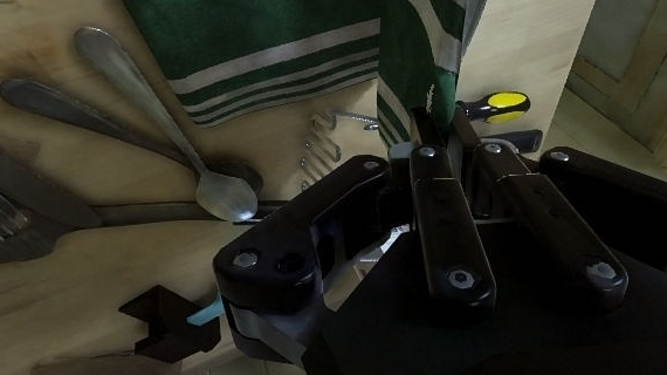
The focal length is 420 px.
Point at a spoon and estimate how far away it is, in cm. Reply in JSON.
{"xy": [234, 199], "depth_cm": 33.7}
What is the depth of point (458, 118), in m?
0.15
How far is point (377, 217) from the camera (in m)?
0.12
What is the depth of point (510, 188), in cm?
10.2
